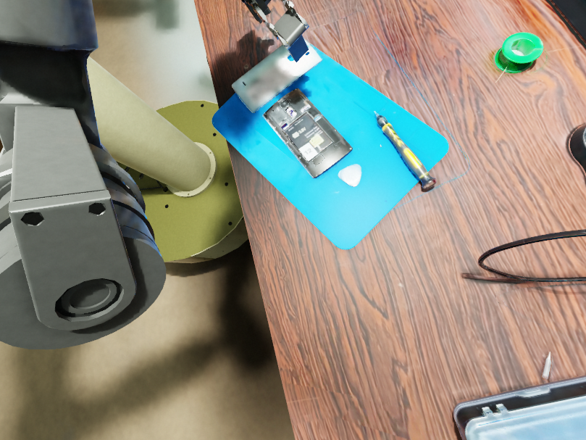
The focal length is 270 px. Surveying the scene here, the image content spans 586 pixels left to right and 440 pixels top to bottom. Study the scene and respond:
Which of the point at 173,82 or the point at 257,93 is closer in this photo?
the point at 257,93

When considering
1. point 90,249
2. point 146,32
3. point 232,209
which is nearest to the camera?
point 90,249

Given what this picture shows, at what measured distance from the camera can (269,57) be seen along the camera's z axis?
429 mm

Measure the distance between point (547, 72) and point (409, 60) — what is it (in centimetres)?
17.1

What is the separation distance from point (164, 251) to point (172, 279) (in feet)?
1.344

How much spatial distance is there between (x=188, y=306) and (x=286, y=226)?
0.981 metres

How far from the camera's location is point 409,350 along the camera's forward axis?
32.2 centimetres

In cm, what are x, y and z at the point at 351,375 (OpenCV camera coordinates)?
(6.9, 18.5, 33.0)

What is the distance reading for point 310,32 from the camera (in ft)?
1.406

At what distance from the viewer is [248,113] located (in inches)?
16.59

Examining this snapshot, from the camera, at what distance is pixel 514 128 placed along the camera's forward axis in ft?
1.122

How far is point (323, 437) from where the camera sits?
0.324 metres

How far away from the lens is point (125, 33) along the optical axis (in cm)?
156.0

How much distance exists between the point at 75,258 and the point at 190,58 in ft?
5.467

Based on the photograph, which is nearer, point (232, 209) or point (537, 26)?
point (537, 26)

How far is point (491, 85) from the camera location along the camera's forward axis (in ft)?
1.171

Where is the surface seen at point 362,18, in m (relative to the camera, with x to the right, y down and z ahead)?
(0.109, -0.319, 0.414)
